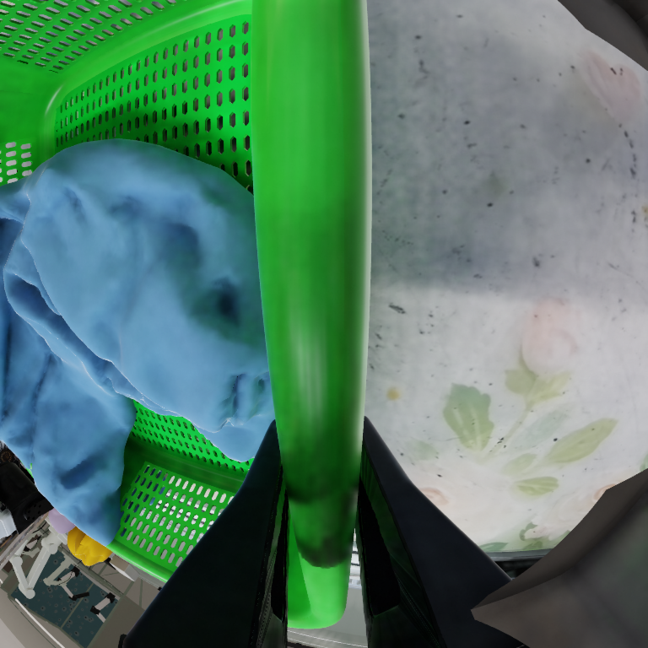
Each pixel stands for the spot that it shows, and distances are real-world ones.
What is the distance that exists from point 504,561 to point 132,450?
36.6 cm

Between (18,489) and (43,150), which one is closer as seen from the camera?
(43,150)

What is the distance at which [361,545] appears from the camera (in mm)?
80

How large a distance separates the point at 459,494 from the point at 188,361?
0.193 metres

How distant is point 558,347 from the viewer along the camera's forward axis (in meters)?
0.135

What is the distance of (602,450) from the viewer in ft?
0.493

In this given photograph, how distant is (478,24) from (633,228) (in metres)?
0.116

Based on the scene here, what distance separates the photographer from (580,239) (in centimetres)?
11.3

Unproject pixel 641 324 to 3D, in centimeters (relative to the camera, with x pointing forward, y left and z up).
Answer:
(11.6, -16.9, 0.0)

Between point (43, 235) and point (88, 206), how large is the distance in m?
0.033

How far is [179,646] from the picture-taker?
26 mm

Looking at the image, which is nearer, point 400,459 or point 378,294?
point 378,294

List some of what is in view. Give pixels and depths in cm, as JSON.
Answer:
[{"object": "green plastic basket", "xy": [331, 78], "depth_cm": 3.3}]

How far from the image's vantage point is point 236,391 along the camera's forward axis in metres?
0.120

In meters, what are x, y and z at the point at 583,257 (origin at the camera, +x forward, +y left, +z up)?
(0.116, -0.119, 0.030)

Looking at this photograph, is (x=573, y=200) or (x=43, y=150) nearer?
(x=573, y=200)

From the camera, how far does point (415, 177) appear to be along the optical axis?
4.88 inches

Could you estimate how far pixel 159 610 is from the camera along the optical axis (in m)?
0.032
